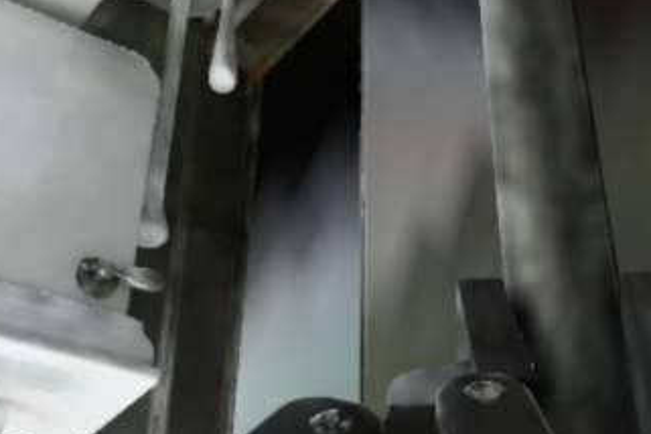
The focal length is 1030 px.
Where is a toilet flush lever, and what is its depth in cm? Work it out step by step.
Pixel: (145, 280)
Edges: (81, 260), (163, 285)
Apparent span = sqrt((163 - 81)**2 + (285 - 260)**2) = 86 px
Real span ~ 8.2 cm
Distance from the camera = focal length * real span / apparent span = 1030 * 8.2 / 86 = 98.2 cm
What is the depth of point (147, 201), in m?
1.21
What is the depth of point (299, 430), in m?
0.12
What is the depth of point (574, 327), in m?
0.16
